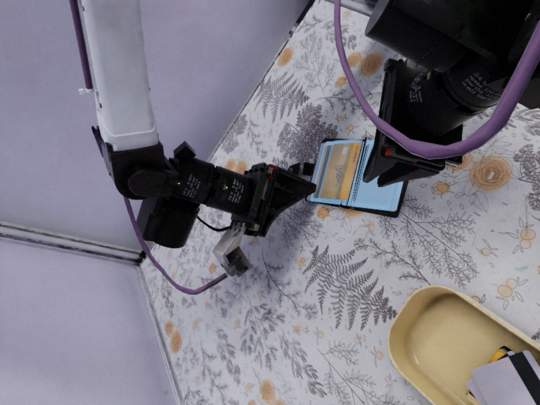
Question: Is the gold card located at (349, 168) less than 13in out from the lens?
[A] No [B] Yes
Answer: A

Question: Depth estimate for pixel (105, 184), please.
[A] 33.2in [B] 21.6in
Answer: A

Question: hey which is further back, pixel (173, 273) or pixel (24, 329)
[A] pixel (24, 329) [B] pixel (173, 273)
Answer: B

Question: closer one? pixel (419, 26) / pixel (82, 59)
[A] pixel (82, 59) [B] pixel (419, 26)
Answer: B

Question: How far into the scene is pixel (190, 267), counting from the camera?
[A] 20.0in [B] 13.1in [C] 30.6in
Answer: C

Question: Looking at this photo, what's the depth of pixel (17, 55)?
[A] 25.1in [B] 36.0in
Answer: A

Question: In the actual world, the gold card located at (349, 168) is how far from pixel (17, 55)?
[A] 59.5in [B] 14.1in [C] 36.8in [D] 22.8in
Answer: D

